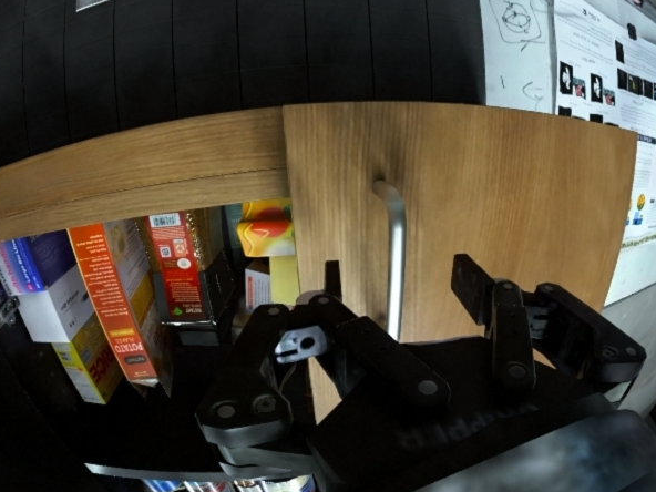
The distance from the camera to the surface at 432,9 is 406 millimetres.
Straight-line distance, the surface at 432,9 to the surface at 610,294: 1280 millimetres.
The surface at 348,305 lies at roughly 214 millimetres from the camera.
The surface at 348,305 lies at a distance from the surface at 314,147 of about 104 millimetres.
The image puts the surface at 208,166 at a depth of 190 millimetres.
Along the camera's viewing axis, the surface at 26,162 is 160 millimetres out.
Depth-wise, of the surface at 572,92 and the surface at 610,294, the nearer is the surface at 572,92.
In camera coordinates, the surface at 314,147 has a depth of 173 millimetres.
